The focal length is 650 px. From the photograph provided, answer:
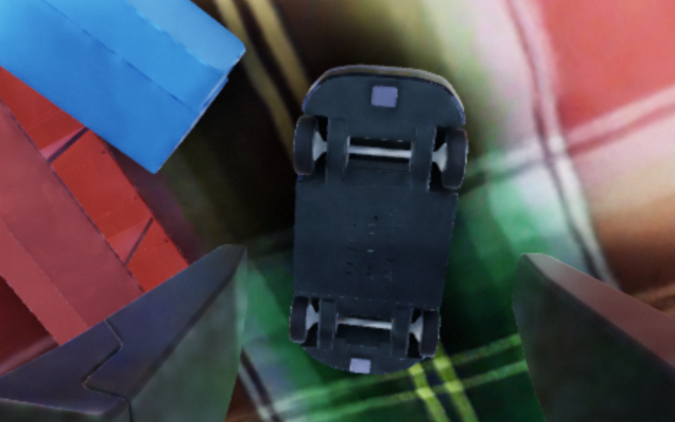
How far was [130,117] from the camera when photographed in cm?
10.1

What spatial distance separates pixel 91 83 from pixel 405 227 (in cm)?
5.6

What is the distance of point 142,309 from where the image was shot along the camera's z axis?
80 millimetres

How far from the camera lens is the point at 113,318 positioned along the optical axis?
0.077m

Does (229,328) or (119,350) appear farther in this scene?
(229,328)

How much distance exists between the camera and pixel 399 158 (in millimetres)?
111

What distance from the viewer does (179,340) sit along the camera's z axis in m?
0.073

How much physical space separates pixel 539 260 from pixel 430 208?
2.0 centimetres

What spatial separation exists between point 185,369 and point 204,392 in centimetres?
1.0

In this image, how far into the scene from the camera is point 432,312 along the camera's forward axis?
0.398 feet

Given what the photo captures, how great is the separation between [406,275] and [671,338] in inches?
1.89

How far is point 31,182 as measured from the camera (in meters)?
0.108

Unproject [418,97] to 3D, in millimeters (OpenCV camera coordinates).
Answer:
(13, -18, 102)

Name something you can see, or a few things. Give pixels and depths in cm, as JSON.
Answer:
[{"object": "upturned dark toy car", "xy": [398, 156], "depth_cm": 10.8}, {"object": "blue block", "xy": [72, 3], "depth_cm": 9.4}]

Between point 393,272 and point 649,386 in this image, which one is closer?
point 649,386

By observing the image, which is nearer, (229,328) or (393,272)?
(229,328)

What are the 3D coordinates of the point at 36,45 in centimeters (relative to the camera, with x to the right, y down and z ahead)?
(-4.5, -2.5, 9.6)

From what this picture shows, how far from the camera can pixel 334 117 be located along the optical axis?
104 mm
